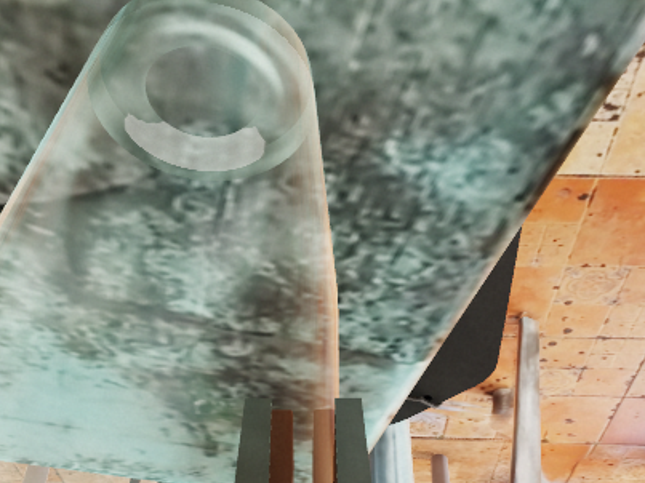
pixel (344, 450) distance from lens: 106 millimeters
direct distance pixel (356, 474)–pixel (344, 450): 4 millimeters
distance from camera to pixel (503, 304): 756 millimeters
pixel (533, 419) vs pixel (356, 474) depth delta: 1111 millimeters
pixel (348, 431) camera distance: 108 millimeters
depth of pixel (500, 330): 788 millimeters
